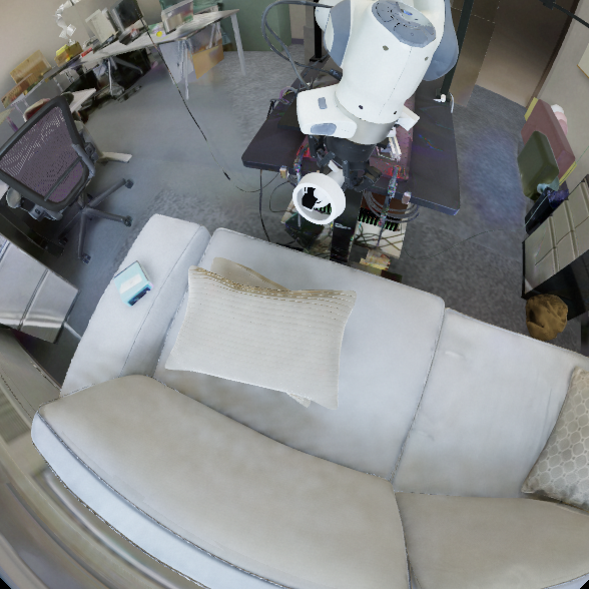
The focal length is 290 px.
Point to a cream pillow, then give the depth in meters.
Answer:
(215, 333), 0.617 meters

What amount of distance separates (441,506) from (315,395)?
513 millimetres

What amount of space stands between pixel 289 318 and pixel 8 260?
1410 mm

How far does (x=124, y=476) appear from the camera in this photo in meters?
0.422

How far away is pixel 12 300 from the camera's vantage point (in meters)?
0.953

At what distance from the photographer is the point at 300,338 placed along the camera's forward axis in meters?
0.609

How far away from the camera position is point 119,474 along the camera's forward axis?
42.2 cm

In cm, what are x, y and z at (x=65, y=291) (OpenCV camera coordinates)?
(-135.9, -0.3, 132.3)

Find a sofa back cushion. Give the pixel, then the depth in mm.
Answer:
(180, 482), 460 mm

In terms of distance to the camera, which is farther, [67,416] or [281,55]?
[67,416]

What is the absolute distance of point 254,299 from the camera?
624mm

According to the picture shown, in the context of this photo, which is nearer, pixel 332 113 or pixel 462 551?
pixel 332 113

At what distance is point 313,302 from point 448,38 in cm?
54.9

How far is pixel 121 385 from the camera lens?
2.298 feet

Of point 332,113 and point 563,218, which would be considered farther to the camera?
point 563,218

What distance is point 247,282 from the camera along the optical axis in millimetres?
769

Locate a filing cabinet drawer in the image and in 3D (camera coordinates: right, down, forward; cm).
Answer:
(540, 239), at (138.9, -29.5, 117.6)

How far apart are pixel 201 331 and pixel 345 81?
1.814 feet

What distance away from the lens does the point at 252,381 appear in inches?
24.45

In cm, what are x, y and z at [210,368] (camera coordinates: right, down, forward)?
(-19.1, 16.9, 62.2)
